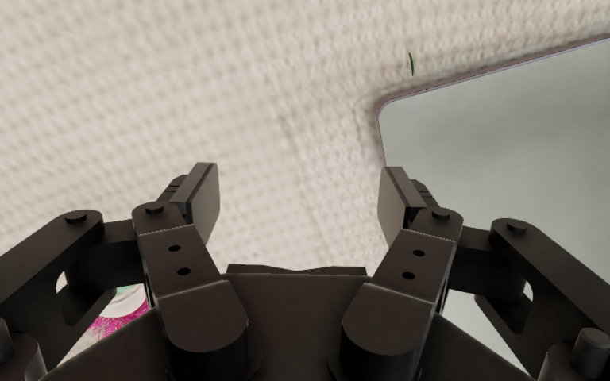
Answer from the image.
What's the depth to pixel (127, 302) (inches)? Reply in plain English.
Maybe 10 inches.
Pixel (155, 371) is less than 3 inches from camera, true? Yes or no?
Yes
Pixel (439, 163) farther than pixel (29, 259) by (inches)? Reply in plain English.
6 inches, approximately.
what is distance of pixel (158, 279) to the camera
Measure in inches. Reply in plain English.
Somewhere near 3 inches.
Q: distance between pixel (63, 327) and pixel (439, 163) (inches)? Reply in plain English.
About 8 inches, straight-line.
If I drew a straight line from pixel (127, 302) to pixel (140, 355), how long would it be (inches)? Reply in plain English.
Somewhere around 9 inches.
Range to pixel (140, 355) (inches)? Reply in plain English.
Its depth is about 3 inches.
